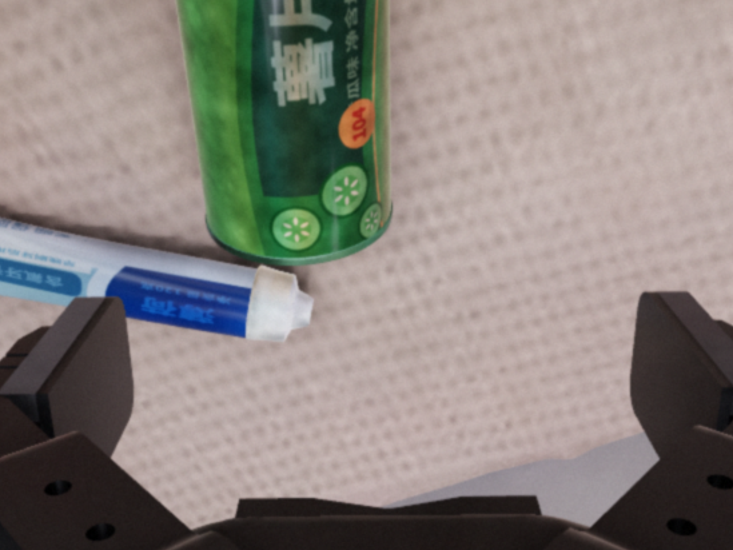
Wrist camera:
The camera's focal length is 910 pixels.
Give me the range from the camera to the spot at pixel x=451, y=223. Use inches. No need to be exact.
15in
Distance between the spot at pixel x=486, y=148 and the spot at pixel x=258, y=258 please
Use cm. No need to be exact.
11cm
